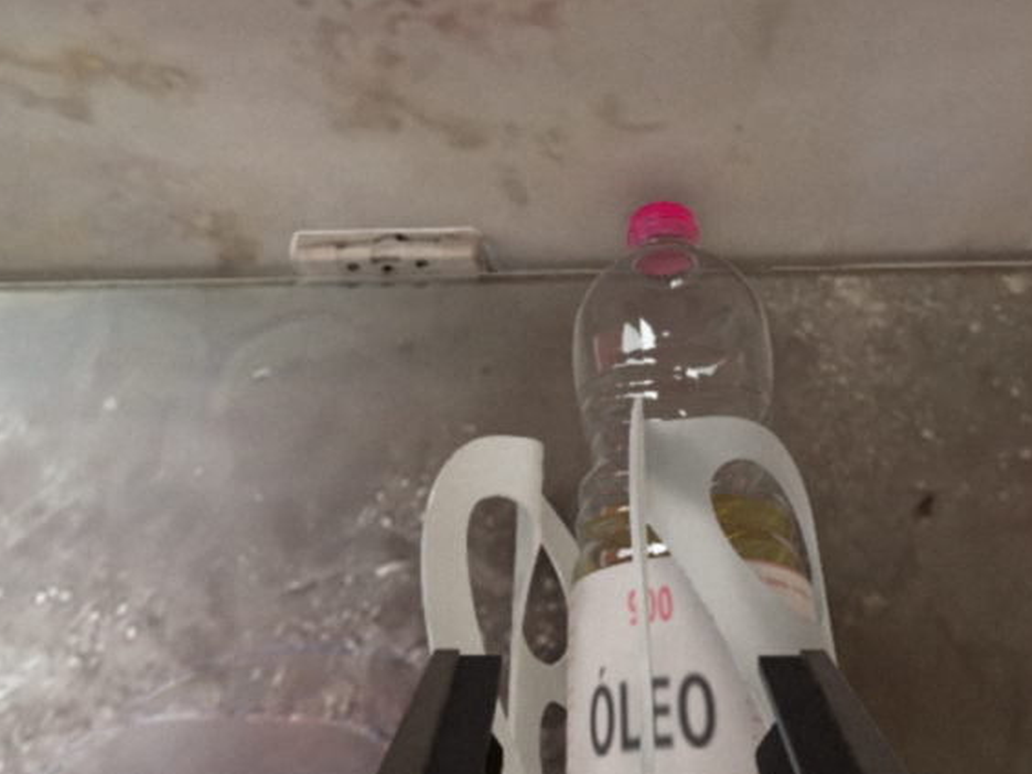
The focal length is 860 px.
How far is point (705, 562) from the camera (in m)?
0.224
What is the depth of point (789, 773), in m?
0.138
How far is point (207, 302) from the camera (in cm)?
36.8
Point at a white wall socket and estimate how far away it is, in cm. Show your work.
Position in the image: (352, 247)
Edges: (289, 253), (482, 250)
Apparent size = √((482 - 289)² + (253 - 250)²) = 193 px
Real size ≈ 8.2 cm
Depth = focal length × real size / apparent size = 860 × 8.2 / 193 = 36.5 cm
